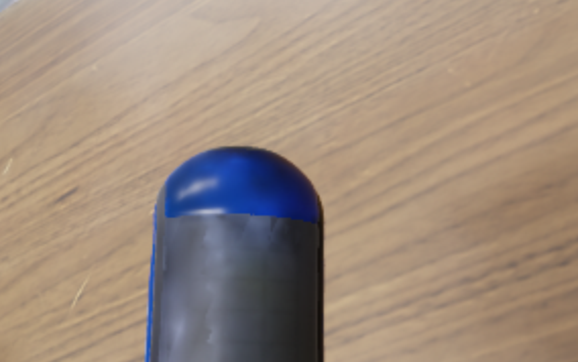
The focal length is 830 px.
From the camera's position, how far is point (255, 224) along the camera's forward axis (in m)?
0.147

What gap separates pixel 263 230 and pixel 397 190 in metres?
0.140

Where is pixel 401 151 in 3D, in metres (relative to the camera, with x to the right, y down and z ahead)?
(0.039, -0.010, 0.284)

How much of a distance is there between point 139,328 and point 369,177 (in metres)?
0.111

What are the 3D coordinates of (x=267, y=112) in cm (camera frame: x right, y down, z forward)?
(-0.8, -2.7, 32.0)

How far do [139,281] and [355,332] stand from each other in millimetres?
100

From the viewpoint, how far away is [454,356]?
0.256 meters

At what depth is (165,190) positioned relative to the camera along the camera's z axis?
156mm

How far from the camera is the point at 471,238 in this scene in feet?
0.861

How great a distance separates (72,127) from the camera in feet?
1.250

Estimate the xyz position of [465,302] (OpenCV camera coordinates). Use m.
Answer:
(0.054, 0.037, 0.258)

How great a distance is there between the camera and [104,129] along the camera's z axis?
369 mm

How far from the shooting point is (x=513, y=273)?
25.3 cm

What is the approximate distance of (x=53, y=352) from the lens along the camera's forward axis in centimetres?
34.8

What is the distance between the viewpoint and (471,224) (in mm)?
264
